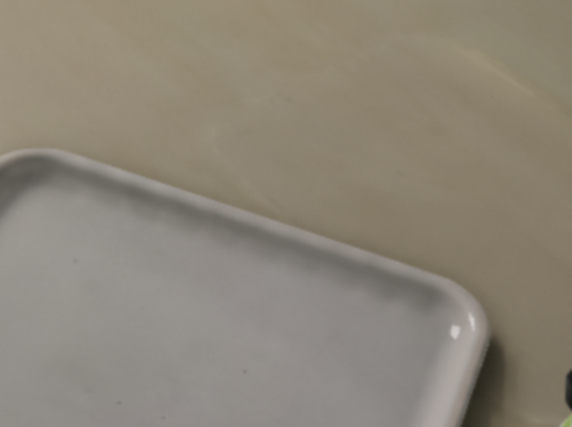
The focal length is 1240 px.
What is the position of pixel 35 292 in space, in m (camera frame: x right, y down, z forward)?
(-0.114, 0.036, 0.568)

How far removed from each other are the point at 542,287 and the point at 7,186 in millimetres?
270

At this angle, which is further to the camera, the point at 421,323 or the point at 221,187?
the point at 221,187

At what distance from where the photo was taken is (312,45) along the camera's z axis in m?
0.75

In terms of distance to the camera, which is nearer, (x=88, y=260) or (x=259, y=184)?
(x=88, y=260)

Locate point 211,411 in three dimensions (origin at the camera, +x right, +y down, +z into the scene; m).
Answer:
(-0.032, 0.084, 0.527)

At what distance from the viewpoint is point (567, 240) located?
25.28 inches

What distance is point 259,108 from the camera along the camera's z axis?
697 mm

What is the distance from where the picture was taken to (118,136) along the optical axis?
66.5 cm

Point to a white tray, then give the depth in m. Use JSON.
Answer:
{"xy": [174, 371], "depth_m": 0.541}

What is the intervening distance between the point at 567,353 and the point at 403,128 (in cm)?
17.7

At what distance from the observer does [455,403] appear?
1.749ft

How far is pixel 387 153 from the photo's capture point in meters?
0.68

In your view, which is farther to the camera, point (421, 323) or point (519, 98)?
point (519, 98)

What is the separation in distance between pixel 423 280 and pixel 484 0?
0.943 ft

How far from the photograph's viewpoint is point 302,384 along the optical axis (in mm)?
544

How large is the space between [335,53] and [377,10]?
0.06 meters

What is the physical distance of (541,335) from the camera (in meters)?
0.59
